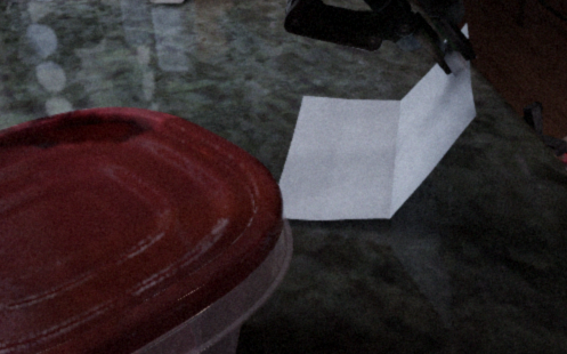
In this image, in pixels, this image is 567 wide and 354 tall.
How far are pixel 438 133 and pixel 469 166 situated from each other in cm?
6.9

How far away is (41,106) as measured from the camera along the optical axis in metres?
0.553

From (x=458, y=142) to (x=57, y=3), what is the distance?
0.564m

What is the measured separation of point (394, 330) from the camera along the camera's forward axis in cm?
31.5

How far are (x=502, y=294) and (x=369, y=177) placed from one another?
11.7 cm

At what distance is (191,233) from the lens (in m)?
0.232

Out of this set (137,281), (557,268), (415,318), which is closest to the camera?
(137,281)

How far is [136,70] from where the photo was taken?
0.610 m

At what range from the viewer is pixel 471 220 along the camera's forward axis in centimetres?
38.5

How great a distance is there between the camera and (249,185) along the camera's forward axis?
25.0 centimetres

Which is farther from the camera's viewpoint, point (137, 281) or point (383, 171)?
point (383, 171)

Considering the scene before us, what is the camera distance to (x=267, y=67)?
23.46 inches

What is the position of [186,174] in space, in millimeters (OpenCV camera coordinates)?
(-40, -1, 269)

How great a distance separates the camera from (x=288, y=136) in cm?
48.4

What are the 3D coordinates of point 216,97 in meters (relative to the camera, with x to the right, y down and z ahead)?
(-0.056, -0.066, 0.548)

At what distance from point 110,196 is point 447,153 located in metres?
0.262

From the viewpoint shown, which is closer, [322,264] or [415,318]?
[415,318]
